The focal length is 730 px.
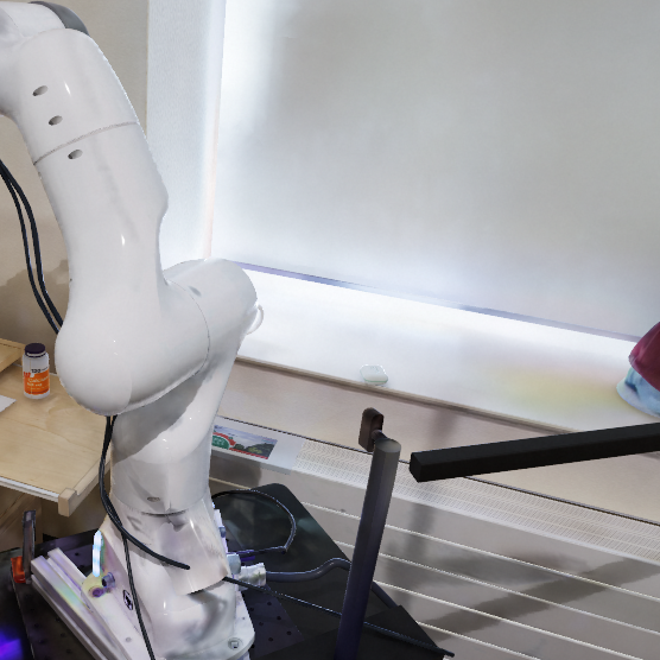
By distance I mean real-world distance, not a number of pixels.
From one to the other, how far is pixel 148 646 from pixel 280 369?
32.45 inches

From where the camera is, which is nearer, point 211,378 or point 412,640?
point 211,378

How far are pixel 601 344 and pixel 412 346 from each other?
1.491 feet

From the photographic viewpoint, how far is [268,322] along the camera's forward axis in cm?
164.1

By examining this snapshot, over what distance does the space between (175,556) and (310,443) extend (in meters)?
0.778

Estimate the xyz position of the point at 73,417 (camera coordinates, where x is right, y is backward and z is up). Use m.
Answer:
(-0.491, -1.333, -0.166)

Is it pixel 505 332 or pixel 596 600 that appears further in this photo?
pixel 505 332

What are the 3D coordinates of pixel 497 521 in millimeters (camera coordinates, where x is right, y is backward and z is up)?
(300, -1383, -352)

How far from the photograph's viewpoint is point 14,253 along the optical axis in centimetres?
151.5

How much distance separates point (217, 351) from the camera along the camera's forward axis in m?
0.725

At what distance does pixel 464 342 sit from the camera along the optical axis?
1.679 meters

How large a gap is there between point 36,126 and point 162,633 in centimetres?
51.7

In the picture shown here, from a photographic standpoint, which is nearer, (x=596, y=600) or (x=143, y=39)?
(x=143, y=39)

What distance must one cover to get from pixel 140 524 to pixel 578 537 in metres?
0.907

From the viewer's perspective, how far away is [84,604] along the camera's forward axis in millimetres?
822

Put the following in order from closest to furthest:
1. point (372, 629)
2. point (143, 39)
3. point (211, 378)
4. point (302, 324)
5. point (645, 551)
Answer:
point (211, 378) → point (372, 629) → point (143, 39) → point (645, 551) → point (302, 324)

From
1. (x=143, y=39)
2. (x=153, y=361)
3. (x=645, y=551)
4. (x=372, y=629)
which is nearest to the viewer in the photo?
(x=153, y=361)

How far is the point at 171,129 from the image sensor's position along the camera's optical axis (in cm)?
146.7

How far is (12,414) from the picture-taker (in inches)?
51.52

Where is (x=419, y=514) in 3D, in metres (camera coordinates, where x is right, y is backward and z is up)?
(0.163, -1.408, -0.350)

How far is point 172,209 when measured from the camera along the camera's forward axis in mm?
1559

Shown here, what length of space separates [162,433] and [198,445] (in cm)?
4.1

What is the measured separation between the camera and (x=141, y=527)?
2.496 feet
